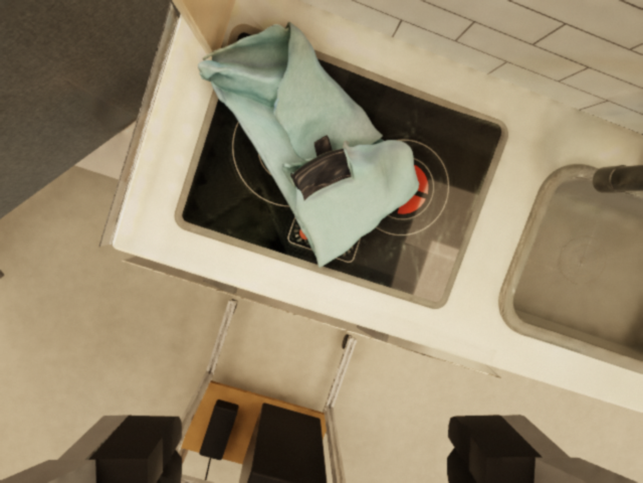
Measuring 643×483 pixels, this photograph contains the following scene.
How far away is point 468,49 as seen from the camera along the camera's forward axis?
34.2cm

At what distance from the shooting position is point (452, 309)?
0.399 metres

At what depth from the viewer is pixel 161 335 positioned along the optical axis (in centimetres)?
107.0

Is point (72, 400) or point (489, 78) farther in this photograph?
point (72, 400)

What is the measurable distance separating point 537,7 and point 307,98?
0.581 ft

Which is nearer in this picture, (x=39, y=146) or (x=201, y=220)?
(x=201, y=220)

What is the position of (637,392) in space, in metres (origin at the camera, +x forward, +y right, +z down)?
(0.422, 0.342, 0.164)

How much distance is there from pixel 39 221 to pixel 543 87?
1150mm

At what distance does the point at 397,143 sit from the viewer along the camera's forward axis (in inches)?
13.25

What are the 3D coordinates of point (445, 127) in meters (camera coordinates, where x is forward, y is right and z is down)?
(0.373, 0.119, -0.109)

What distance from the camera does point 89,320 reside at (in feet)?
3.456

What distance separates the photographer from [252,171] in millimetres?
367

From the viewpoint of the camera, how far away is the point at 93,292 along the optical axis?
41.17 inches

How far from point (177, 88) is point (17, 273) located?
97.3 cm

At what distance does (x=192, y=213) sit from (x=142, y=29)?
0.514 meters

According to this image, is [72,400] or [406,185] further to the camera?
[72,400]

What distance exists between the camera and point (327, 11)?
35.9 cm

